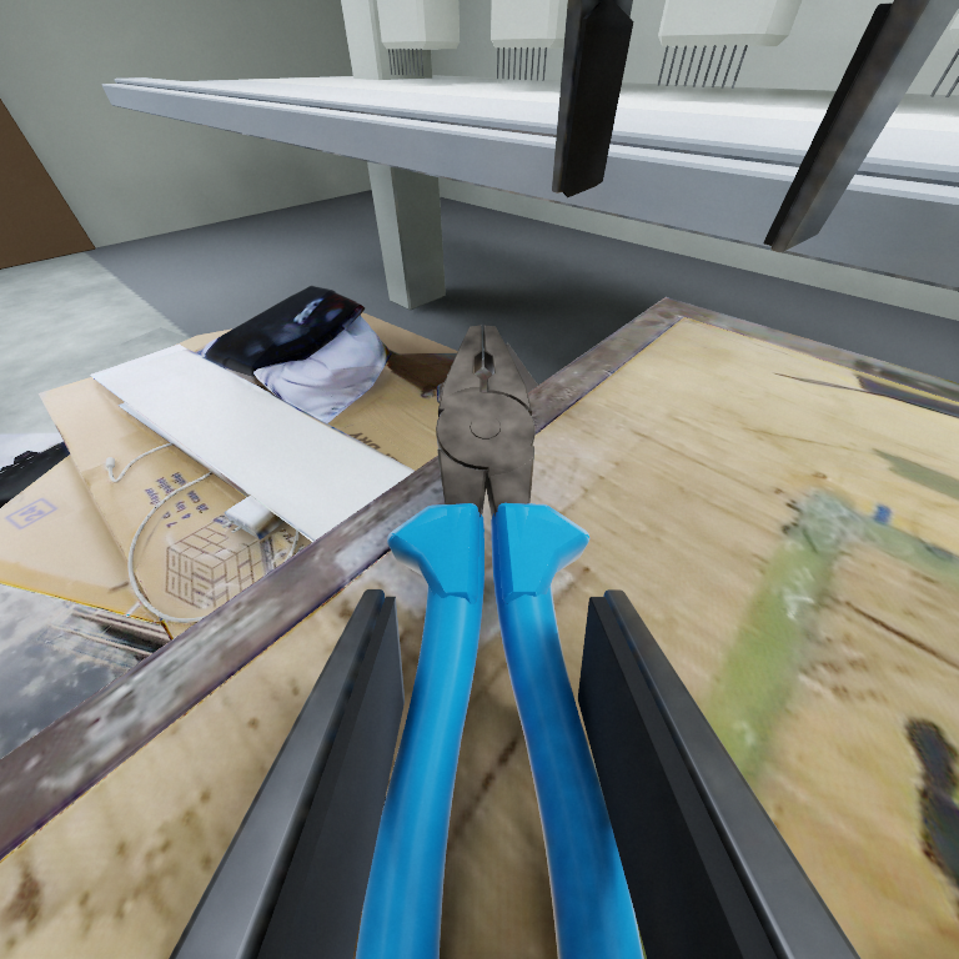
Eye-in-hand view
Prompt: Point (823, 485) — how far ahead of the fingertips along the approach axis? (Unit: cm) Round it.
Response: 8 cm

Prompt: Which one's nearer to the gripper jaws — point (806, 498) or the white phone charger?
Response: point (806, 498)

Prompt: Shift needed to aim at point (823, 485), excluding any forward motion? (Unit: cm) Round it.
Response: right 14 cm, then up 1 cm

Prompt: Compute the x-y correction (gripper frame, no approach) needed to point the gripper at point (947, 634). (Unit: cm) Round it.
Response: right 14 cm, then down 2 cm

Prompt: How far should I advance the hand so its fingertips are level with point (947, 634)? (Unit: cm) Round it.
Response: 3 cm

